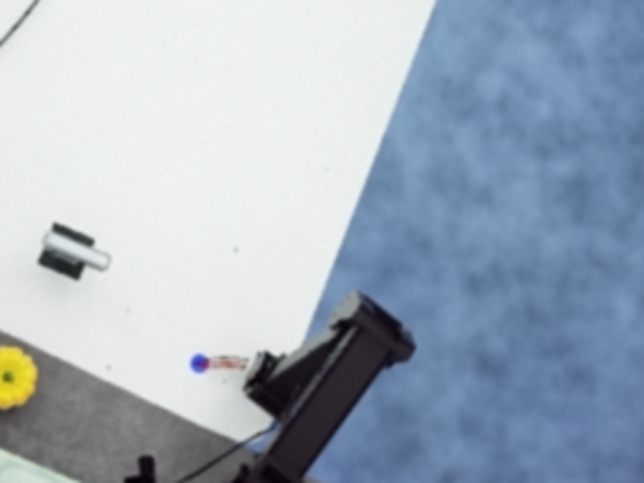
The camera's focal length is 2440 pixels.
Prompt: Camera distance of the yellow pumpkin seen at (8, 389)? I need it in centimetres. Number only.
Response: 311

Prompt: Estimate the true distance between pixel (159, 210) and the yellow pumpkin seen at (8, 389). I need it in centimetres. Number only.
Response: 32

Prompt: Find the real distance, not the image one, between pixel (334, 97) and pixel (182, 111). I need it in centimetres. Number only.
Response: 21

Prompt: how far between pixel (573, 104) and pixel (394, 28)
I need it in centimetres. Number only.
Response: 93

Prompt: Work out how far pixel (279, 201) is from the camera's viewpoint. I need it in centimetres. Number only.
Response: 327

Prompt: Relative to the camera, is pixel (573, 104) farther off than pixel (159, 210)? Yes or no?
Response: yes

